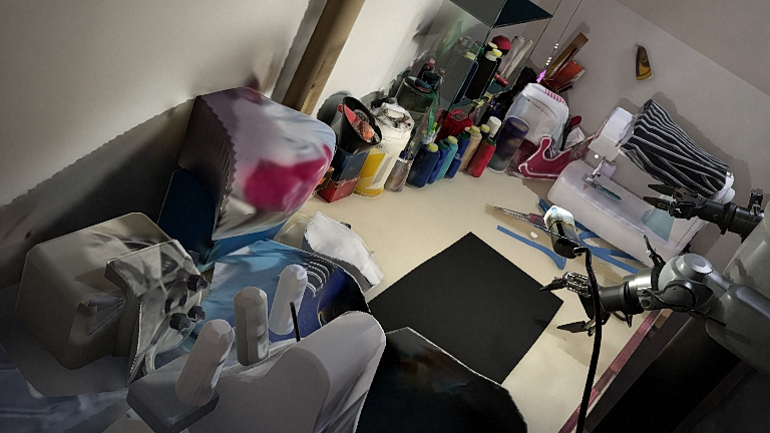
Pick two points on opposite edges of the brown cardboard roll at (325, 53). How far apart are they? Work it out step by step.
Real size: about 5.7 cm
Edges: (307, 45), (337, 58)
Size in pixels = sqrt((337 - 307)^2 + (58 - 45)^2) = 33 px
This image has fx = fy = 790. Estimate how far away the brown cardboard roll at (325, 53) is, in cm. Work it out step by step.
Depth = focal length * real size / size in pixels = 790 * 5.7 / 33 = 136.5 cm
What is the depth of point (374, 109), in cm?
176.8
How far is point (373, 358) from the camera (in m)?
0.98
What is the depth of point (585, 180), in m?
2.13
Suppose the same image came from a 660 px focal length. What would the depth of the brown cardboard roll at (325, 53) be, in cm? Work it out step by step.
Depth = focal length * real size / size in pixels = 660 * 5.7 / 33 = 114.0 cm
